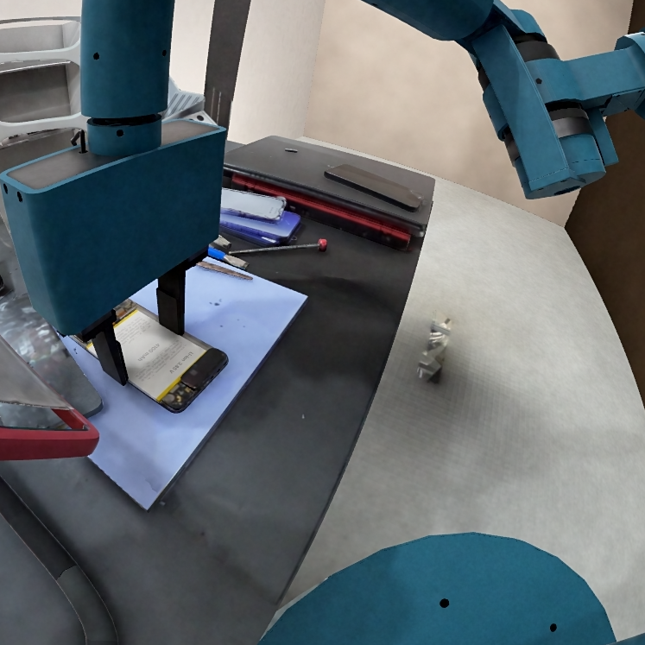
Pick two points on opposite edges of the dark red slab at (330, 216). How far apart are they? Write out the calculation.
Actual size ~ 27.7 cm
Edges: (231, 182), (408, 244)
Apparent size = sqrt((408 - 231)**2 + (244 - 182)**2) = 188 px
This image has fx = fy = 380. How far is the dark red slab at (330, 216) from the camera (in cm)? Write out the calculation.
Distance = focal length * actual size / apparent size = 380 * 27.7 / 188 = 56.0 cm
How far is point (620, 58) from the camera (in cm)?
17.2
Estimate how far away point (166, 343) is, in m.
0.29
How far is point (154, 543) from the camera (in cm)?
17.2
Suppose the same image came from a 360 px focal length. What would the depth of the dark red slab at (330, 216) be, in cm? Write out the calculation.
Distance = focal length * actual size / apparent size = 360 * 27.7 / 188 = 53.0 cm
